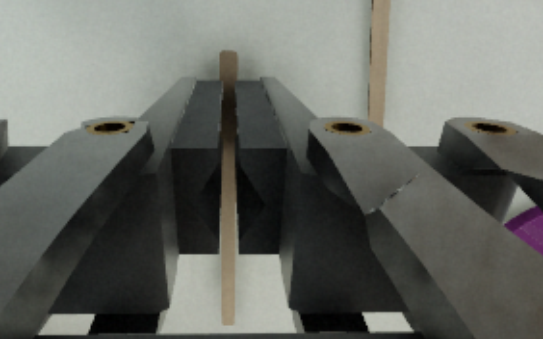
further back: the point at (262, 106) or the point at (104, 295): point at (262, 106)
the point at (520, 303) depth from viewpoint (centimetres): 2.2
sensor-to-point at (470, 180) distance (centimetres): 4.9
